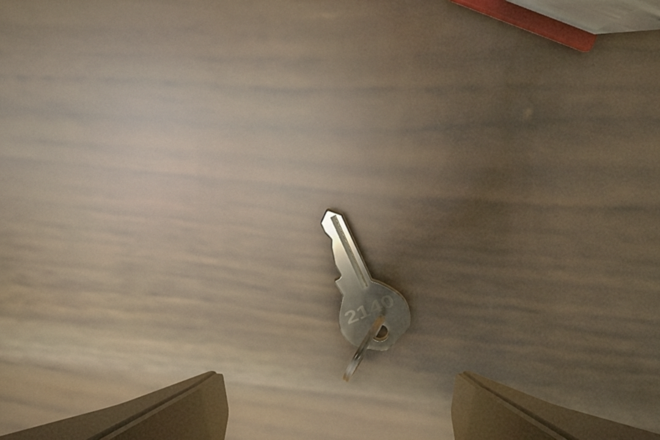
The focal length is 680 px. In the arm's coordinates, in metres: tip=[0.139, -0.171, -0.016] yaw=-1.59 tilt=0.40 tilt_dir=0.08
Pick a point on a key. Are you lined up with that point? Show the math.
Key: at (388, 310)
Where the gripper would land: (349, 301)
Gap right in the image ~ 0.010 m
Gap up in the image ~ -0.003 m
Image right, in the arm's axes = (cos(yaw), sin(yaw)) = (cos(-1.59), sin(-1.59)) = (-0.019, -1.000)
Image up, in the arm's axes = (-sin(yaw), cos(yaw)) = (1.000, -0.019)
Move = gap right * image right + gap up * image up = 0.010 * (-0.019, -1.000) + (-0.003) * (1.000, -0.019) = (-0.003, -0.010) m
Goal = tip + move = (0.139, -0.171) + (-0.003, -0.010) = (0.136, -0.181) m
Length of the move = sqrt((-0.003)**2 + (-0.010)**2) = 0.010 m
Lined up (within 0.02 m)? 0.010 < 0.02, so yes
